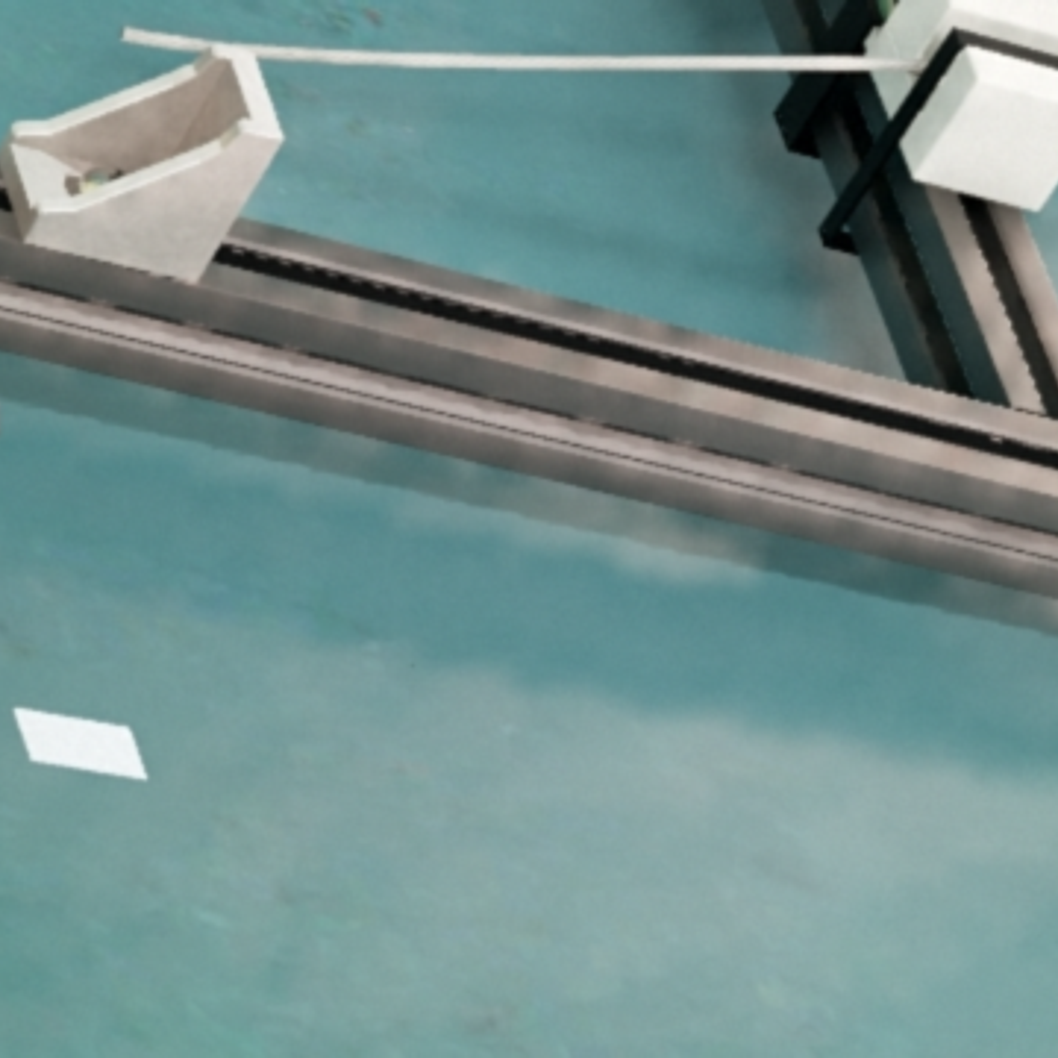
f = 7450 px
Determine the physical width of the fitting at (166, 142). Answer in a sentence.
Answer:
The breadth of the fitting at (166, 142) is about 0.039 m.
